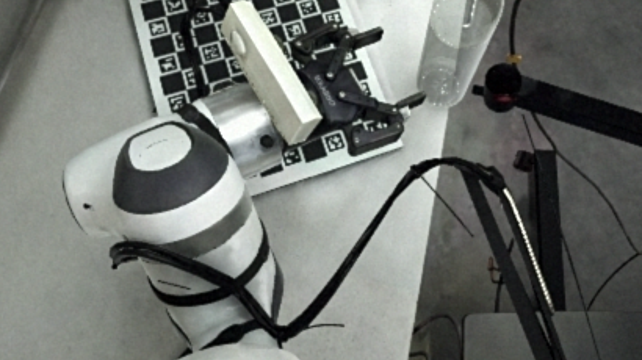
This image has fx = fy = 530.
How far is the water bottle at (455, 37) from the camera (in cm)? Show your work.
True size ~ 7.0 cm
Endpoints: (427, 28), (486, 48)
Apparent size = sqrt((486 - 427)**2 + (48 - 28)**2) = 62 px
Distance = focal length * true size / apparent size = 530 * 7.0 / 62 = 59.8 cm
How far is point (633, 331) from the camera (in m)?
0.72
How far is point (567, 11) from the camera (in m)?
1.80
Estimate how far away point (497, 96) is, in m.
0.43
